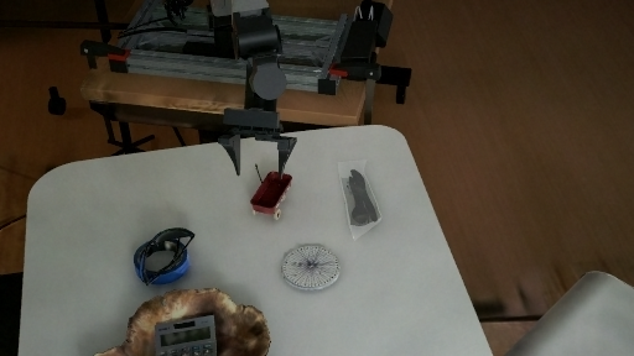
camera-to-black sunglasses seen at (183, 233) distance (meters):
1.81
camera-to-red wagon seen at (265, 193) distance (meters):
1.90
camera-to-white round coaster seen at (316, 256) distance (meters):
1.79
camera-to-blue tape roll seen at (169, 276) distance (meters):
1.75
camera-to-pixel (299, 151) distance (meters):
2.03
